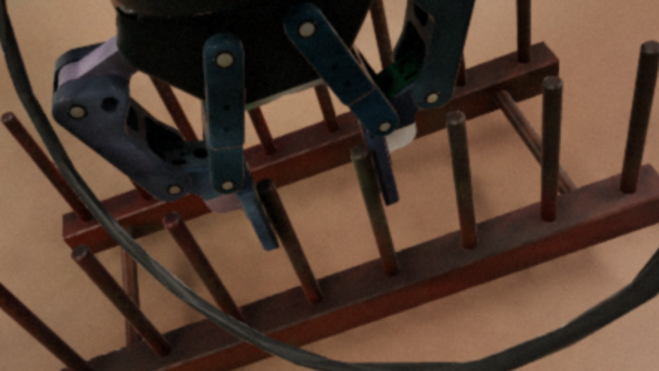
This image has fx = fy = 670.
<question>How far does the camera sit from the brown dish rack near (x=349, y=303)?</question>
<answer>Depth: 32.0 centimeters.</answer>
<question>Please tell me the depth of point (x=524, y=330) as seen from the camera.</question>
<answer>Point (x=524, y=330) sits about 35.7 centimeters away.</answer>
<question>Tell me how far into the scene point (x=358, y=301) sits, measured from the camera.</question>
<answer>The depth is 32.0 centimeters.</answer>
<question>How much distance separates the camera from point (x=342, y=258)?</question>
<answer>That's 40.3 centimeters.</answer>
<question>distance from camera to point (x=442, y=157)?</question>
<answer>Close to 43.8 centimeters.</answer>
